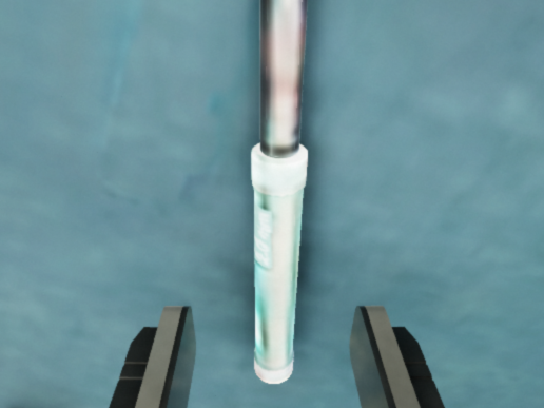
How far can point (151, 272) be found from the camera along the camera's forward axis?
15.1 centimetres

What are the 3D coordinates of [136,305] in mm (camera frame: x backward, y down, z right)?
(-161, 41, -54)

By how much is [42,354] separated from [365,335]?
0.15m

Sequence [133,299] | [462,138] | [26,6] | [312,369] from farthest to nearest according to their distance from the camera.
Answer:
[312,369] → [133,299] → [462,138] → [26,6]

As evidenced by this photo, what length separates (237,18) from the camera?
3.99 inches

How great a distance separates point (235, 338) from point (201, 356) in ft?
0.07

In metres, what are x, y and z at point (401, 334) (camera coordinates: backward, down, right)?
(-0.106, 0.034, 0.033)

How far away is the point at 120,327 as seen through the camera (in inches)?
6.63

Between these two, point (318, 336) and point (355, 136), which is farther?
point (318, 336)

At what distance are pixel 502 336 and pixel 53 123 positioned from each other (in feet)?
0.62

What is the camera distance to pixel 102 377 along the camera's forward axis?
18.9cm

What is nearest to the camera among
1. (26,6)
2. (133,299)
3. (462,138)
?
(26,6)

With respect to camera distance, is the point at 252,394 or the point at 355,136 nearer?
the point at 355,136

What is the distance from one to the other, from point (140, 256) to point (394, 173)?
0.307 ft

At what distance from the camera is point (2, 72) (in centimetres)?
10.8

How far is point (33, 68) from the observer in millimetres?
108

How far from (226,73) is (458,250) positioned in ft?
0.33

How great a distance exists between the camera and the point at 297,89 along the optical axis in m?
0.10

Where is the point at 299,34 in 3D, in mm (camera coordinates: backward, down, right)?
(-91, -39, 6)

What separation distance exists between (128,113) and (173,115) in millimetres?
13

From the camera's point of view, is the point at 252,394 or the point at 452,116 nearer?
the point at 452,116

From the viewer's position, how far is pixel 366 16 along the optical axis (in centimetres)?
10.2

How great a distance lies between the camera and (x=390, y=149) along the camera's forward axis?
0.403ft
